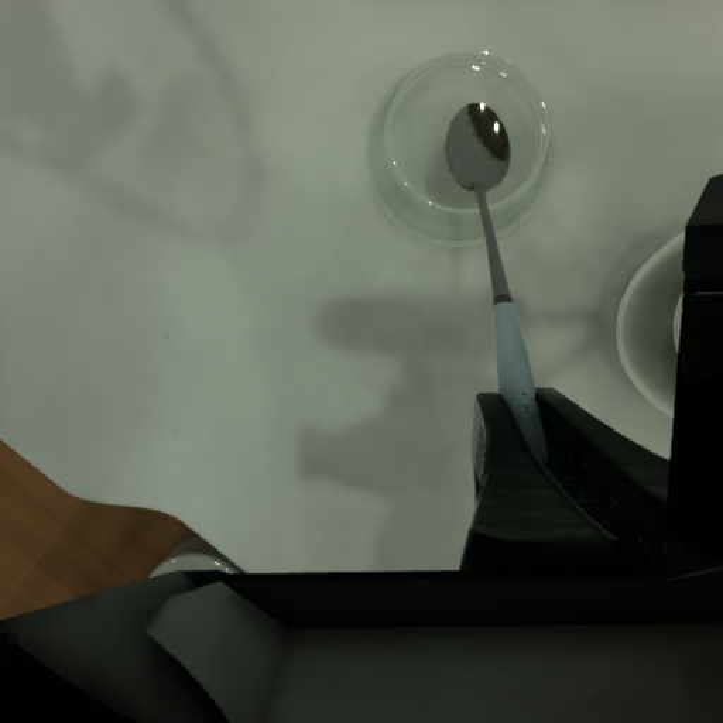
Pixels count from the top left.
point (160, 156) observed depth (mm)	211
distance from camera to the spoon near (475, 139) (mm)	170
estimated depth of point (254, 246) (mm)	211
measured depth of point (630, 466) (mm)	89
